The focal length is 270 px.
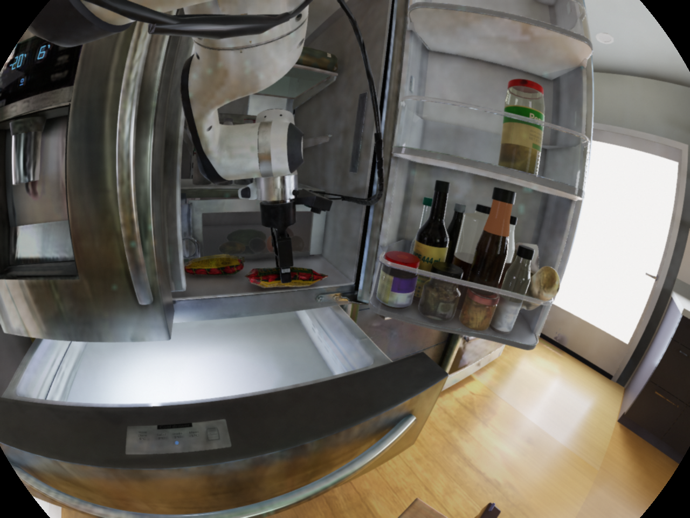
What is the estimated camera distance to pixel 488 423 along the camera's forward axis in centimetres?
117.2

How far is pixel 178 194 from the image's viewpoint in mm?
422

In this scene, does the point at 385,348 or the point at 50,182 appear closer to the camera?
the point at 50,182

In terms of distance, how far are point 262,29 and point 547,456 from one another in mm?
1789

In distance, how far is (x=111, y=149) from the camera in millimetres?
258

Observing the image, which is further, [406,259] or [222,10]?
[406,259]

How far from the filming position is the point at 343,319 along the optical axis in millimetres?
657

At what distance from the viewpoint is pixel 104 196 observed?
0.902 feet

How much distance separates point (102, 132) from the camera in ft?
0.792

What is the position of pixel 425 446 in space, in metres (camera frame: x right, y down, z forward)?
(0.392, 0.911, 1.056)

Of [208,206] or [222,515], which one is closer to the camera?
[222,515]

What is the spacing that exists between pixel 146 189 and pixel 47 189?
272 millimetres

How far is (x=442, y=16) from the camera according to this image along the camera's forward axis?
0.307 m

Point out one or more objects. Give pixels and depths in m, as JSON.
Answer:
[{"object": "dark sauce bottle", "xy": [498, 226], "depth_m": 0.377}, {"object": "door bin", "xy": [428, 301], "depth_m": 0.433}, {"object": "burrito packet", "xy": [306, 279], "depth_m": 0.585}]

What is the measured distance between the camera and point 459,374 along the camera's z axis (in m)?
1.440

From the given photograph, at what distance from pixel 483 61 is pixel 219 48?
56.0 cm

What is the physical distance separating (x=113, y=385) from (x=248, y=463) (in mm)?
448

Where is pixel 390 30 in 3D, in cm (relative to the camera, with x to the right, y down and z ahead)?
(10.9, -54.4, 47.7)
